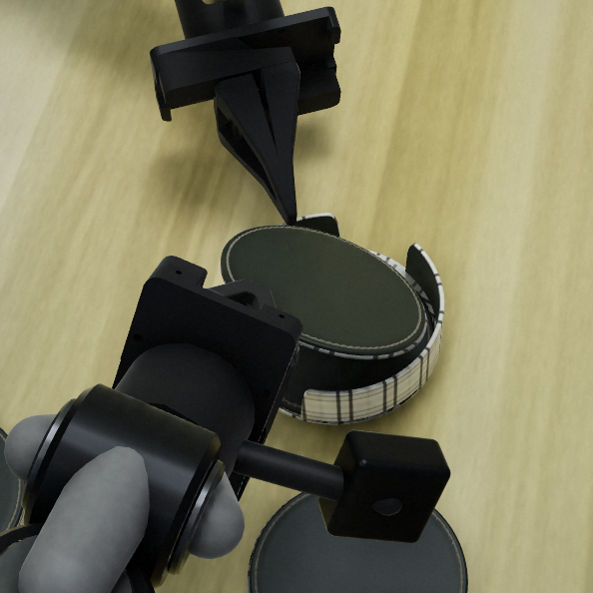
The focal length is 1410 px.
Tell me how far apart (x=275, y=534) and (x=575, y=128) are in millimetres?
315

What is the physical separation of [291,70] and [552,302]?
189 mm

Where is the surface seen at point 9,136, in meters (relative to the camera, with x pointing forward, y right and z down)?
(0.845, -0.172, -0.096)

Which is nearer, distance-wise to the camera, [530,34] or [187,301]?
[187,301]

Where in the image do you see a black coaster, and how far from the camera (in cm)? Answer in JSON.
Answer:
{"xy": [375, 320], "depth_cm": 67.8}

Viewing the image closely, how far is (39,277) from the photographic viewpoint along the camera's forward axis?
2.577 feet

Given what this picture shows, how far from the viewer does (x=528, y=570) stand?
2.227 feet

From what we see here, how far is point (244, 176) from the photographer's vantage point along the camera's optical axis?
2.698 ft

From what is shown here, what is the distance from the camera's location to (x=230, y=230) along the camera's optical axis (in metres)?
0.800

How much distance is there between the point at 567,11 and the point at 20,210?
1.192ft

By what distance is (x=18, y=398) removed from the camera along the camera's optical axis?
741mm

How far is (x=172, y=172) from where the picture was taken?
82.6 centimetres

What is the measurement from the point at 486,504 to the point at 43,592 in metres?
0.327

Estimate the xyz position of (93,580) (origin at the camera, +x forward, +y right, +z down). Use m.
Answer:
(0.424, -0.061, 0.086)

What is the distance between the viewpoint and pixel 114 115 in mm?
852

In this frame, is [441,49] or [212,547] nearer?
[212,547]

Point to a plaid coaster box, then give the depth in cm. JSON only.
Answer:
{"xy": [328, 399], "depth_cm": 69.9}

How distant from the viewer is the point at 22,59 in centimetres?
88.1

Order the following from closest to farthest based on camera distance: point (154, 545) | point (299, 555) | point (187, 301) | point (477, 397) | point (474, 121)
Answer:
1. point (154, 545)
2. point (187, 301)
3. point (299, 555)
4. point (477, 397)
5. point (474, 121)
